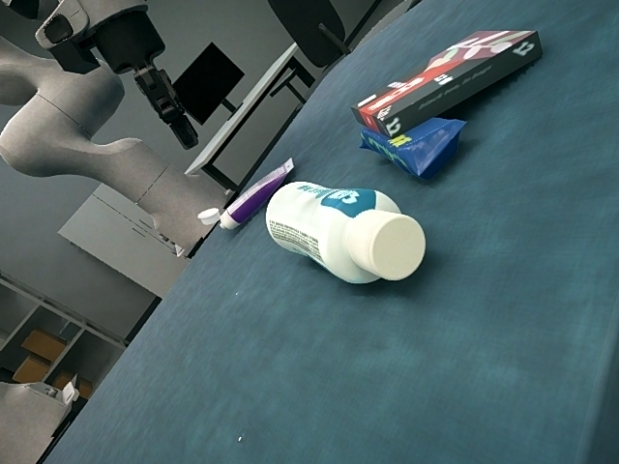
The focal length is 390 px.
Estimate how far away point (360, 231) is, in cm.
22.4
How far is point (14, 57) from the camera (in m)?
0.682
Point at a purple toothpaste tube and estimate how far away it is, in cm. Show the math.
Pixel: (250, 201)
Opposite edges: (231, 218), (292, 164)
Size in the image = √((292 - 231)² + (218 - 164)²) = 81 px
True size ≈ 13.0 cm
Distance = focal length × true size / size in the image = 390 × 13.0 / 81 = 62.6 cm
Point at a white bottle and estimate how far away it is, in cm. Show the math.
Pixel: (318, 211)
Opposite edges: (317, 261), (341, 189)
Size in the image = √((341 - 317)² + (261 - 189)²) = 76 px
True size ≈ 5.2 cm
Distance = focal length × true size / size in the image = 390 × 5.2 / 76 = 26.7 cm
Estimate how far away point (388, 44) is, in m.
0.672
